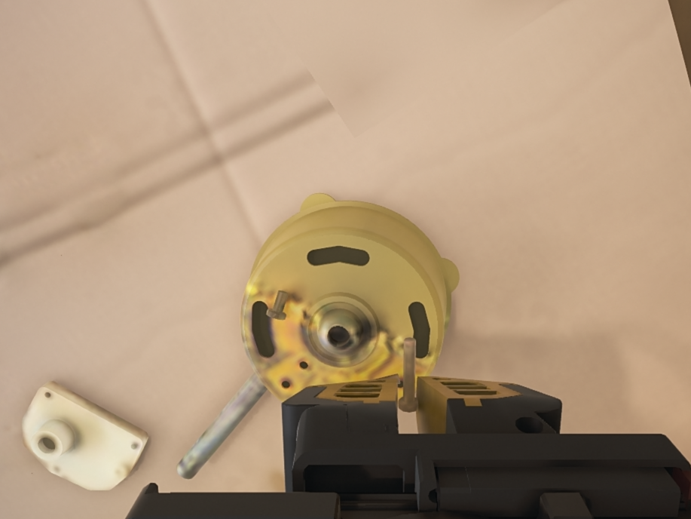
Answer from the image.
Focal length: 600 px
To grasp the cream gearbox cover plate, what opening width is needed?
approx. 5.2 cm

the depth at the cream gearbox cover plate?
approx. 25.8 cm

